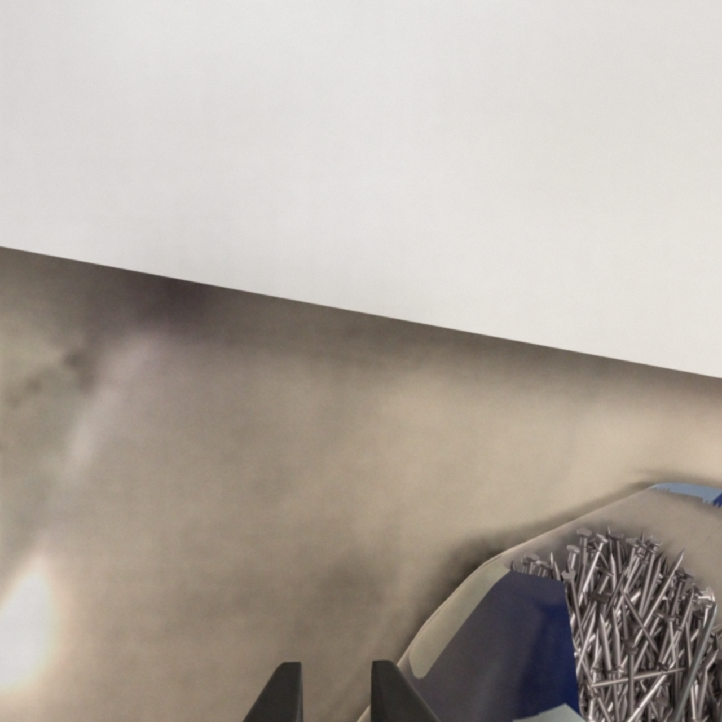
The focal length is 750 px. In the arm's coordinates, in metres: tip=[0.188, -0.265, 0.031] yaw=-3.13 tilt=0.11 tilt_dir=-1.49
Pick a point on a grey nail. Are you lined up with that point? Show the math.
Grey nail: at (681, 703)
Going straight down, the gripper lands at: (332, 499)
Gap right in the image: about 0.081 m
Gap up in the image: about -0.045 m
Image right, in the arm's axes = (cos(yaw), sin(yaw)) = (cos(-3.13), sin(-3.13)) = (-1.000, -0.012)
Image up, in the arm's axes = (-sin(yaw), cos(yaw)) = (0.012, -1.000)
Move = gap right * image right + gap up * image up = 0.081 * (-1.000, -0.012) + (-0.045) * (0.012, -1.000) = (-0.082, 0.044) m
Target = tip + move = (0.188, -0.265) + (-0.082, 0.044) = (0.106, -0.221) m
Distance to move = sqrt((-0.082)^2 + 0.044^2) = 0.093 m
Lined up (within 0.02 m)? 0.093 >= 0.02, so no
